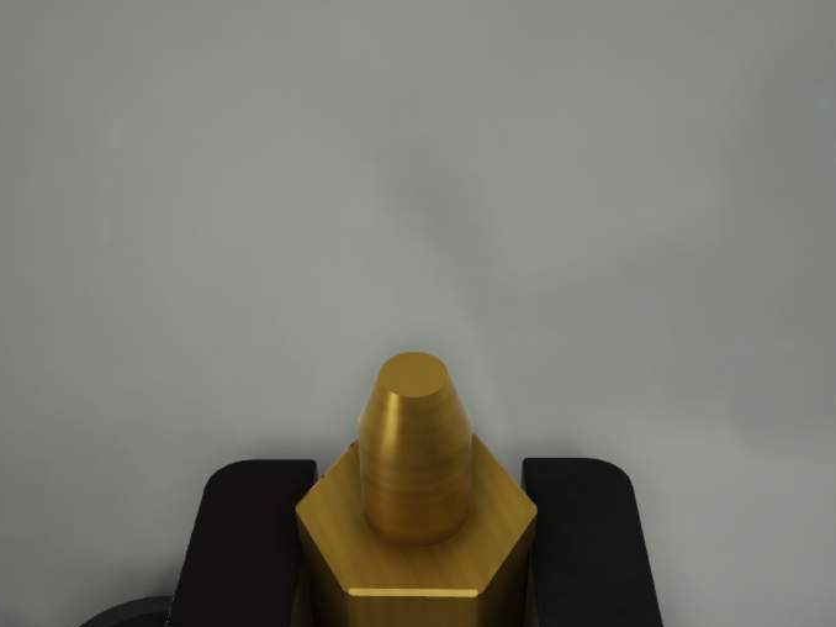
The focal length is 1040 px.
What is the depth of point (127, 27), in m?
0.069
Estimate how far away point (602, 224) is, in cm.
8.0
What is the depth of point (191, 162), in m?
0.076
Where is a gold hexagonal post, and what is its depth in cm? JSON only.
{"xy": [429, 535], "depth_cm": 6.5}
